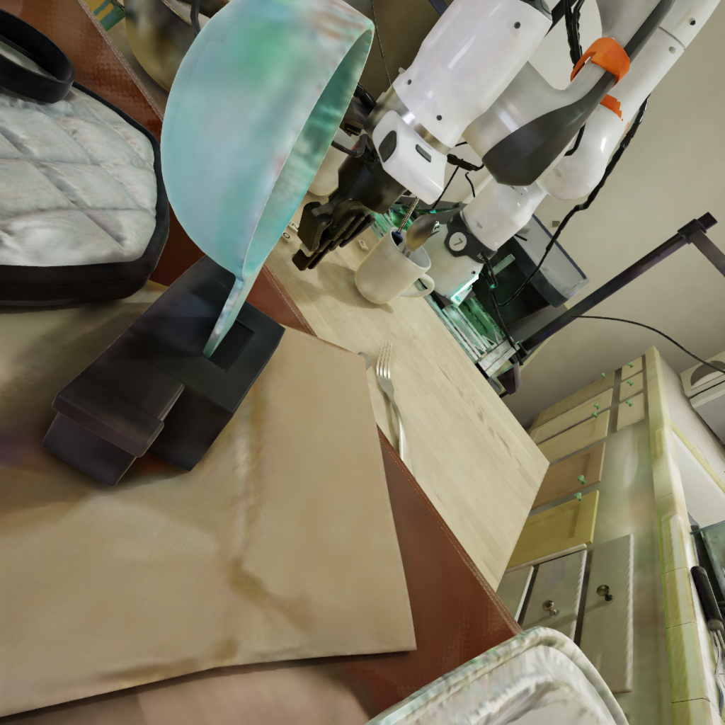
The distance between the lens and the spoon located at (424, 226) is 54 centimetres.
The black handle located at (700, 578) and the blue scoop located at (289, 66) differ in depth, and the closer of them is the blue scoop.
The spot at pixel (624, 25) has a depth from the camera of 44 centimetres.
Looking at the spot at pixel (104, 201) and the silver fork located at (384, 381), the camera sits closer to the spot at pixel (104, 201).
